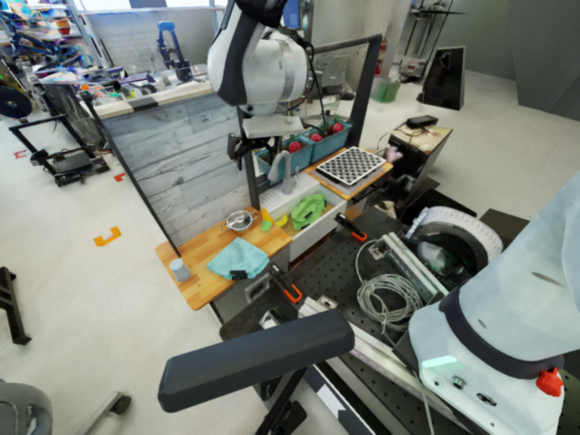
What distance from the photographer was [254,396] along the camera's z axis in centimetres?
96.6

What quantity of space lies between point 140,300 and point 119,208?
33.28 inches

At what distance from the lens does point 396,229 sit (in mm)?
701

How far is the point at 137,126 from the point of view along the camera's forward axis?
1.699ft

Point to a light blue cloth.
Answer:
(239,257)

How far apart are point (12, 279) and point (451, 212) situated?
7.027 ft

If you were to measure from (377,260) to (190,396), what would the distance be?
1.731ft

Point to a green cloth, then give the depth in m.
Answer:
[306,214], 1.009 m

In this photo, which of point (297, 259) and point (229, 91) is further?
point (297, 259)

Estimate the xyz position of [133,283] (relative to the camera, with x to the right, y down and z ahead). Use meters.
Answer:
(-0.903, 0.381, 1.301)

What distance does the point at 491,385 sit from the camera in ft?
1.02

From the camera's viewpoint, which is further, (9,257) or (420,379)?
(9,257)

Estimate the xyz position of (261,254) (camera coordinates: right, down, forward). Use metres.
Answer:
(-0.096, 0.124, 0.765)

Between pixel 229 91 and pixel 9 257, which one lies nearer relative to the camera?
pixel 229 91

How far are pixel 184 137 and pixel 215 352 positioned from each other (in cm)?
56.8

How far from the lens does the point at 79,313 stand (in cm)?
118.1

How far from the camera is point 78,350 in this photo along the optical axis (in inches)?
42.08

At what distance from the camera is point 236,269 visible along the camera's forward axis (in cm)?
71.9

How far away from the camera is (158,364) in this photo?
1038 mm
